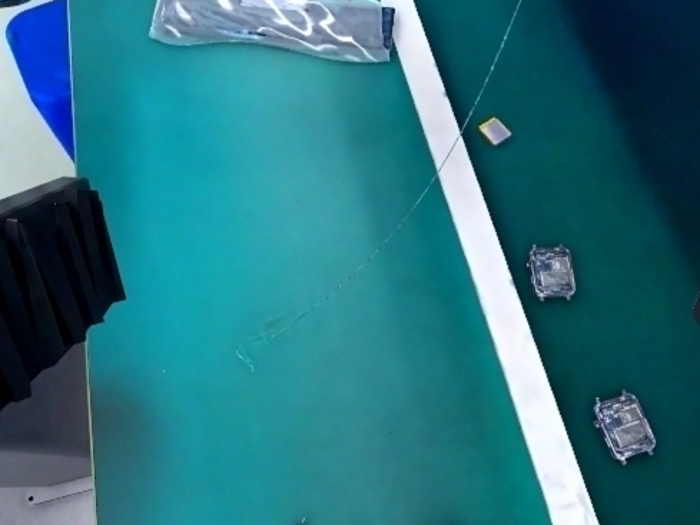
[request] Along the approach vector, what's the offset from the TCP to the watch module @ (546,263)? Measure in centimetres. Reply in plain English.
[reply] Along the tool axis, the watch module @ (546,263) sits beyond the tool tip by 37.8 cm.
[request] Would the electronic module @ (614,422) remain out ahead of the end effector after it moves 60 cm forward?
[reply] no
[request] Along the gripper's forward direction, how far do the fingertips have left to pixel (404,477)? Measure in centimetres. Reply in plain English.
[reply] The approach depth from the fingertips to pixel (404,477) is about 23.9 cm.
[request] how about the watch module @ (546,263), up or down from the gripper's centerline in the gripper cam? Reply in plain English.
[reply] In this camera frame, the fingers aim at the watch module @ (546,263) once they move down.
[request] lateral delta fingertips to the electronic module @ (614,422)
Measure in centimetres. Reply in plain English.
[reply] The lateral move that lines the hand up with the electronic module @ (614,422) is 16.8 cm to the right.
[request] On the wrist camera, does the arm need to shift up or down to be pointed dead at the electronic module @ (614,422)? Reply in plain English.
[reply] As shown by the wrist cam, the gripper reaches the electronic module @ (614,422) in aim by moving down.
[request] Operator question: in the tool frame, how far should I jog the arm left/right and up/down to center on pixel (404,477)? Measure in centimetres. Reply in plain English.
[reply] The alignment correction needed for pixel (404,477) in the end effector's frame is 1.2 cm to the left and 29.8 cm down.
